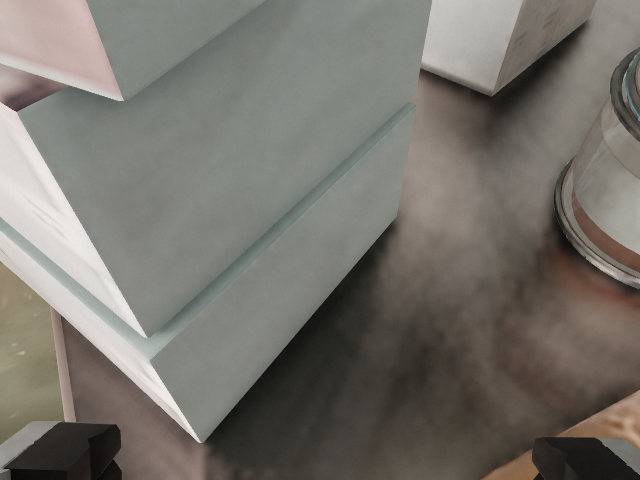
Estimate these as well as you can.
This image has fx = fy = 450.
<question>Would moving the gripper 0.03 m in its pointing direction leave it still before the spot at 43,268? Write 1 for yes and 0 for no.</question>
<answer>1</answer>
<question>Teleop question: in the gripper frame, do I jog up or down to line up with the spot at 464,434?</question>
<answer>Down.</answer>
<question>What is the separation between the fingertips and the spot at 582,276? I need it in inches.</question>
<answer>6.8 in.</answer>
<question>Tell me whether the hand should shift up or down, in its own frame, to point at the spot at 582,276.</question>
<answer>Up.</answer>
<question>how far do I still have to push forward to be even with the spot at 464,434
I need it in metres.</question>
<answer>0.073 m.</answer>
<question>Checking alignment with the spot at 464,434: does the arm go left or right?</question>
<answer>Right.</answer>
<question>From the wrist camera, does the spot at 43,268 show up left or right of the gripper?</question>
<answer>Left.</answer>
